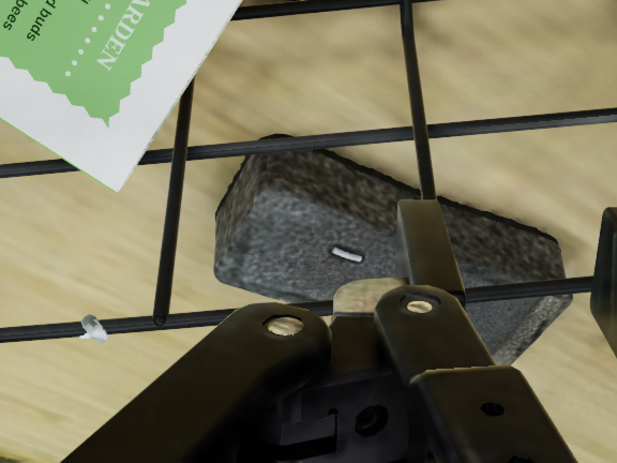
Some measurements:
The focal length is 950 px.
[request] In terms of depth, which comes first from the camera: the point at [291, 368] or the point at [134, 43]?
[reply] point at [291, 368]
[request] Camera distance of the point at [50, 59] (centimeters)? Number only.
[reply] 25.2
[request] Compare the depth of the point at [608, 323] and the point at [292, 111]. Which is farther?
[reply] point at [292, 111]
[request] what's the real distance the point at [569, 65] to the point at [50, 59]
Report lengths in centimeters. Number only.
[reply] 16.4
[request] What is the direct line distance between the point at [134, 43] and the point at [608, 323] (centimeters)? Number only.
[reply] 14.5
